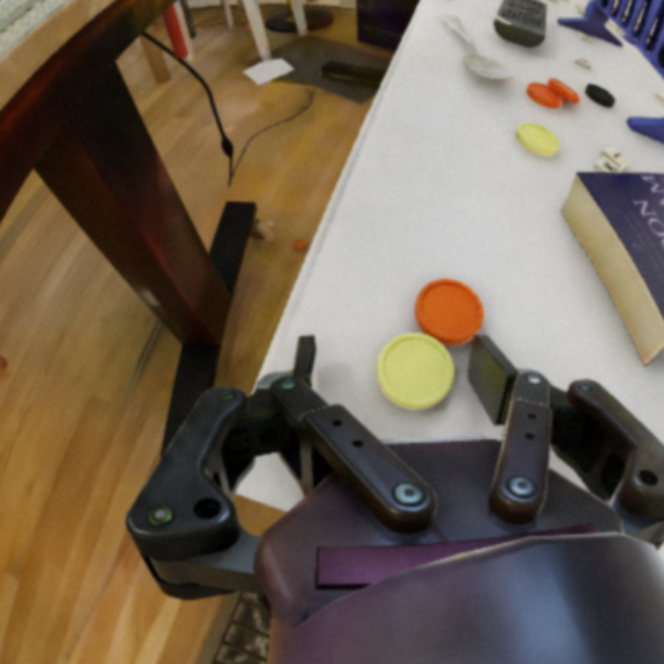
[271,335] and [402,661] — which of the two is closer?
[402,661]

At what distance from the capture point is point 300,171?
1.089m

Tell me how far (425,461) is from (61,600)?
0.975m

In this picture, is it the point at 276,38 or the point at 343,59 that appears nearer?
the point at 343,59

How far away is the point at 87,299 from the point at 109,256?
576 mm

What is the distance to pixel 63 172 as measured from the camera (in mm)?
327

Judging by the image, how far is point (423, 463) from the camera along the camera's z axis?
90 millimetres

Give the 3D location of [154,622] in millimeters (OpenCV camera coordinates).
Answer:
(-349, 577, 599)

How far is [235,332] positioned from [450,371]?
0.755 meters

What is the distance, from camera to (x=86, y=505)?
0.702 m

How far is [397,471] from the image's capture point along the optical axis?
0.259 ft

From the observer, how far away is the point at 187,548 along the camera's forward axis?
2.71 inches

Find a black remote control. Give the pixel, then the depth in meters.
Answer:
[513, 13], 0.317 meters

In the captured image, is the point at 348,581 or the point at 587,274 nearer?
the point at 348,581

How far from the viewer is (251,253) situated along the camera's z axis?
3.164 feet

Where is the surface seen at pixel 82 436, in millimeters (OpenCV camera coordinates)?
(-566, 232, 770)

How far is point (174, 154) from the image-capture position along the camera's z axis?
1160 mm

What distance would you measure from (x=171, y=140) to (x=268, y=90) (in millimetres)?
405
